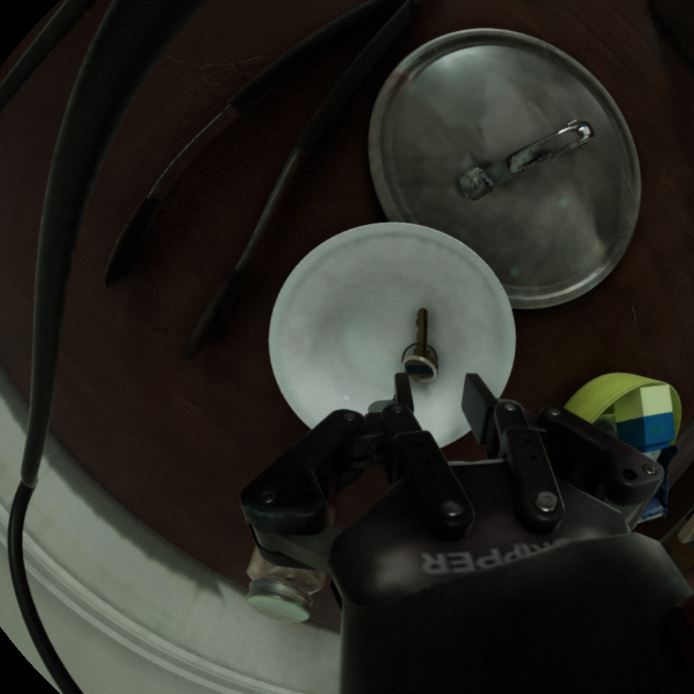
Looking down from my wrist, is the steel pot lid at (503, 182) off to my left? no
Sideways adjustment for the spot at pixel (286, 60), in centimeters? 8.3 cm left
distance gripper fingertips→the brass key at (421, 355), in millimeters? about 35 mm
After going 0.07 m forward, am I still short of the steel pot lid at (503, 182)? no
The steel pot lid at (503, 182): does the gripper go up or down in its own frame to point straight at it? up
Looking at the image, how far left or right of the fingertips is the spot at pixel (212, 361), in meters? 0.149 m left
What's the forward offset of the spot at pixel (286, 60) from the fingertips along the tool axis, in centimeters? about 2.1 cm
